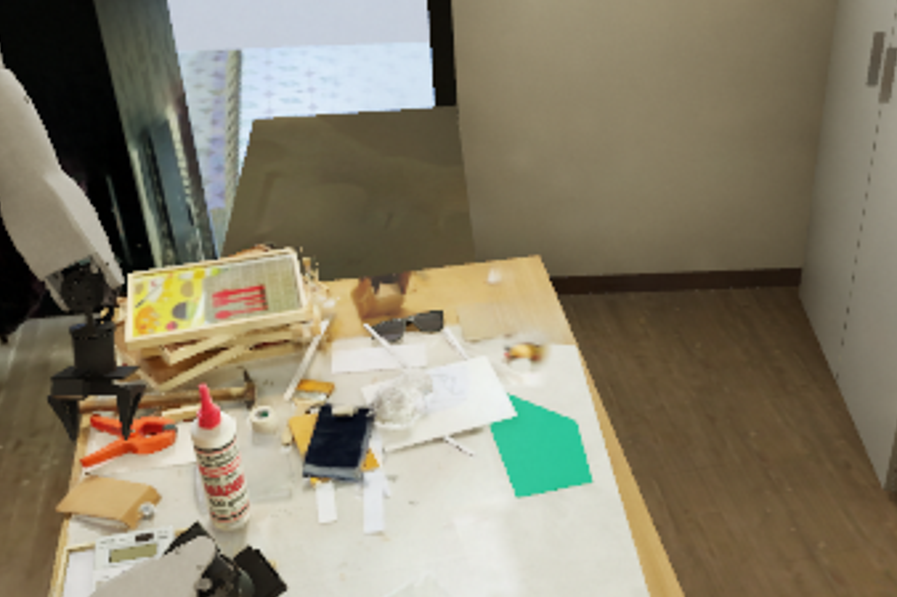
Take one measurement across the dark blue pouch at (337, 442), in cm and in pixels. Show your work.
Actual span ≈ 9.7 cm
Edges: (310, 437), (368, 449)
Span in the image = √((368 − 310)² + (449 − 437)²) = 59 px
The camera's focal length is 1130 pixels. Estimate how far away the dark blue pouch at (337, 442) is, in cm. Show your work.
Distance from the camera = focal length × actual span ÷ span in the image = 1130 × 9.7 ÷ 59 = 185.8 cm
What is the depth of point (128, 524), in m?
1.662
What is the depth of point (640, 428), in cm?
319.1
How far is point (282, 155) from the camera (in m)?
2.849
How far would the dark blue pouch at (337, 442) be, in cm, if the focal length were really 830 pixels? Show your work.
Distance from the camera = focal length × actual span ÷ span in the image = 830 × 9.7 ÷ 59 = 136.5 cm
